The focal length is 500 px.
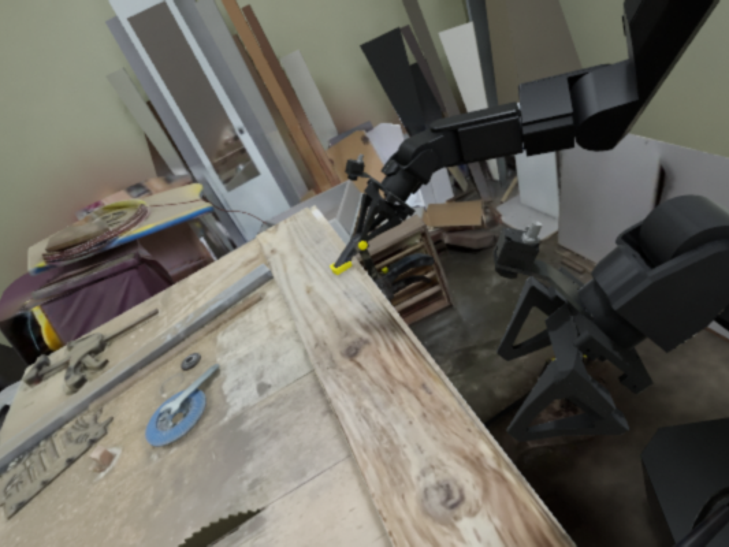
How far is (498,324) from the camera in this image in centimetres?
199.1

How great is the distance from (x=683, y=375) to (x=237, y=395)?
138.9 cm

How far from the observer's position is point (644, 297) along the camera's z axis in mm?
330

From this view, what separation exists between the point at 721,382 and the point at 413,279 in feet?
3.589

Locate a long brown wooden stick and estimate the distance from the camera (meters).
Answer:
(240,309), 0.991 meters

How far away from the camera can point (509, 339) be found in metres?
0.464

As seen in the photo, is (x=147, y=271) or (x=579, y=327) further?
(x=147, y=271)

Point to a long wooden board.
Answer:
(379, 402)

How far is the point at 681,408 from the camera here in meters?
1.457

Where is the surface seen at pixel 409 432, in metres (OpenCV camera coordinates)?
(0.054, 0.189, 0.593)

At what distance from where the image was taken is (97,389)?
946mm

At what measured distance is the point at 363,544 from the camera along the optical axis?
532mm

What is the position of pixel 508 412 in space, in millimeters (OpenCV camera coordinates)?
(475, 459, 1656)

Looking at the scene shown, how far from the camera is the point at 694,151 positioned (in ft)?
5.183

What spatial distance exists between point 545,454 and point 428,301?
0.884 m

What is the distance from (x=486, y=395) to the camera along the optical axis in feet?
5.754

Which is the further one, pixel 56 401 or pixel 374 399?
pixel 56 401

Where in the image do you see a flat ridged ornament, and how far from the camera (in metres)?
[6,494], 0.834 metres

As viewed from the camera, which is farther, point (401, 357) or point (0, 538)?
point (0, 538)

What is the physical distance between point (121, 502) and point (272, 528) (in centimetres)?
28.0

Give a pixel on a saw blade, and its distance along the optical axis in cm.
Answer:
(233, 520), 60.4 cm
